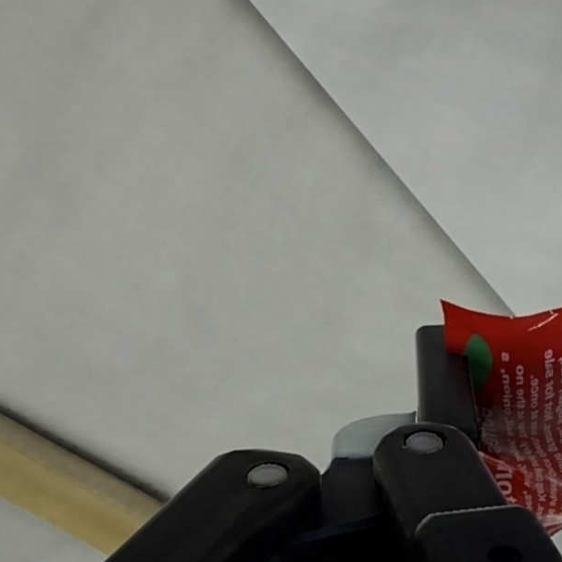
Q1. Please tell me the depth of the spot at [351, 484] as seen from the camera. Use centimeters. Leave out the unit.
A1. 12.9

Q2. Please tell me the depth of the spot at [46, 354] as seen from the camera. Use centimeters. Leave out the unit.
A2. 29.2

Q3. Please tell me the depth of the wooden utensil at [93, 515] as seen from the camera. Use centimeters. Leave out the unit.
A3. 32.3

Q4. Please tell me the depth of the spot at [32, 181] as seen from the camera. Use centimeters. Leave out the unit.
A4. 25.3

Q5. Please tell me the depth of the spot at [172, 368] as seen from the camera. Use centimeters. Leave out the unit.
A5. 29.3

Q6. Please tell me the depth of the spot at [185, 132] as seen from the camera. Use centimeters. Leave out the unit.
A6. 24.1

